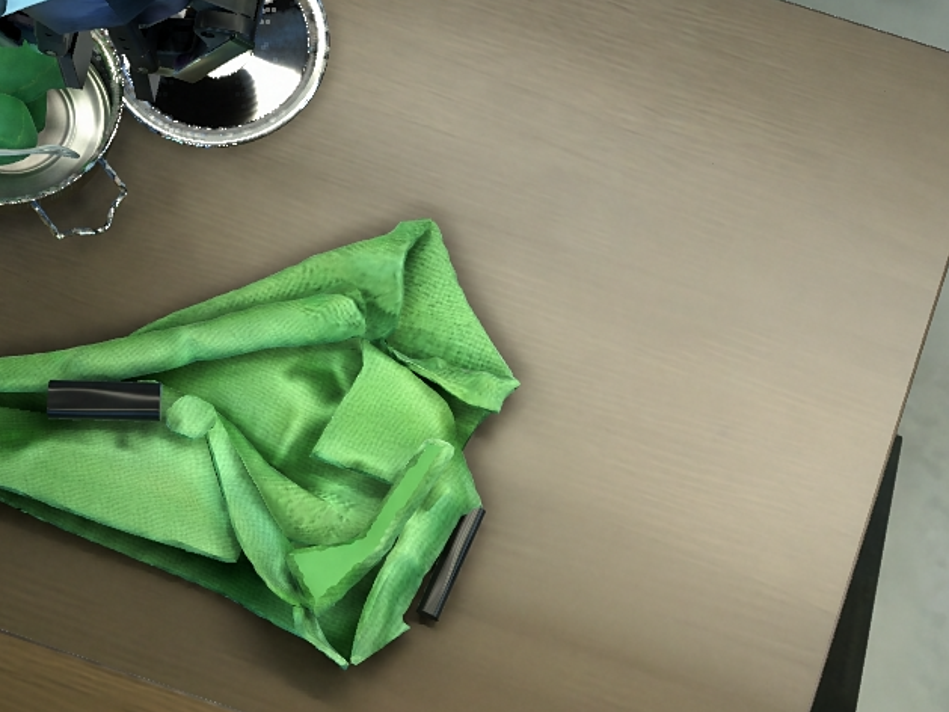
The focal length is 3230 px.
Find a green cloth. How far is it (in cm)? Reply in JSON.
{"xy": [242, 469], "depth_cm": 131.8}
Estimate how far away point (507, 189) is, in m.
1.379
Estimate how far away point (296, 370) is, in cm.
134.6
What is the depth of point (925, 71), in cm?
139.9
